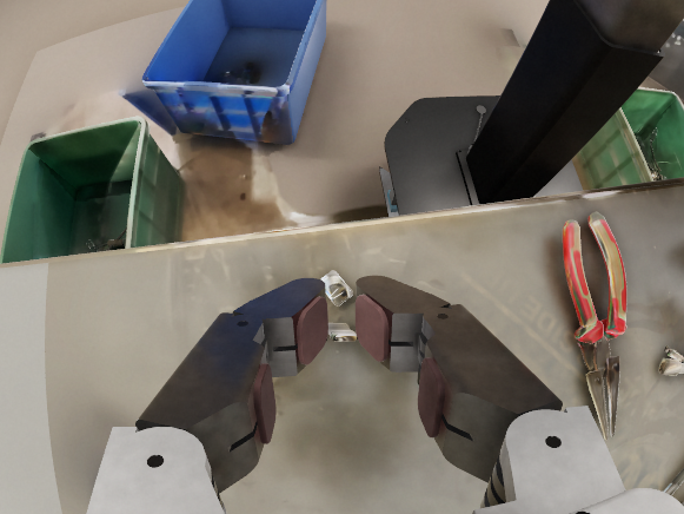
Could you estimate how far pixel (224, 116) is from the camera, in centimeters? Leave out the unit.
104.8
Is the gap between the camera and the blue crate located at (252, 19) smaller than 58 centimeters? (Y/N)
N
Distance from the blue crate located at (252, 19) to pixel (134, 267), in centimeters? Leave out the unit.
141.7
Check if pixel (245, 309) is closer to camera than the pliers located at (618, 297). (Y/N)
Y
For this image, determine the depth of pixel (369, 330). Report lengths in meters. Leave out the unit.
0.189
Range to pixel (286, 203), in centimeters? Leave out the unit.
112.1
